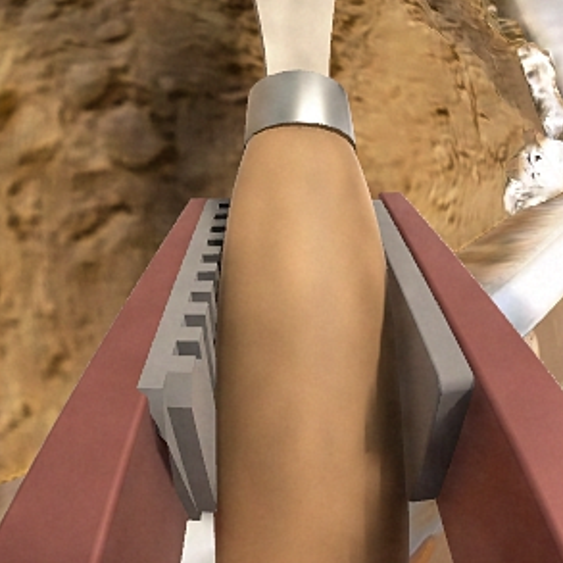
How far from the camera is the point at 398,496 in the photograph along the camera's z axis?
43 millimetres

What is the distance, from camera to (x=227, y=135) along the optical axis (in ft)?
0.385

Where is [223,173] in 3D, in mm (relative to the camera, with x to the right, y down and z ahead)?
(-15, -27, 115)

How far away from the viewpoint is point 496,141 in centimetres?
16.8

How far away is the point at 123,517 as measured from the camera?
0.027m

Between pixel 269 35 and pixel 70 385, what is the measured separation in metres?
0.086

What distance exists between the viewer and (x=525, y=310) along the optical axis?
4.70 inches

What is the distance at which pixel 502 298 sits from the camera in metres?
0.114

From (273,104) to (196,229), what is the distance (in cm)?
1.9

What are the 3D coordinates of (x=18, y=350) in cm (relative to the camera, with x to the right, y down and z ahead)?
(-6.1, 1.8, 9.7)

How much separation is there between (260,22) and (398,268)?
4.3cm

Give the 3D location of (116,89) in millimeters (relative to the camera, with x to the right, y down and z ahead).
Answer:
(-40, -45, 100)

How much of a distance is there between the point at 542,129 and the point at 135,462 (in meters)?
0.216

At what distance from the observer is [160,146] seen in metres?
0.108

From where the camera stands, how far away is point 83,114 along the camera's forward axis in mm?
99

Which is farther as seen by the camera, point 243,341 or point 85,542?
point 243,341

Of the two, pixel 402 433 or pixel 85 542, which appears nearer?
pixel 85 542

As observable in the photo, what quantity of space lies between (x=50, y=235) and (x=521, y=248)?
130mm

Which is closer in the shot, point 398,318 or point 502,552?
point 502,552

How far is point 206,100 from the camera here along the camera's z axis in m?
0.113
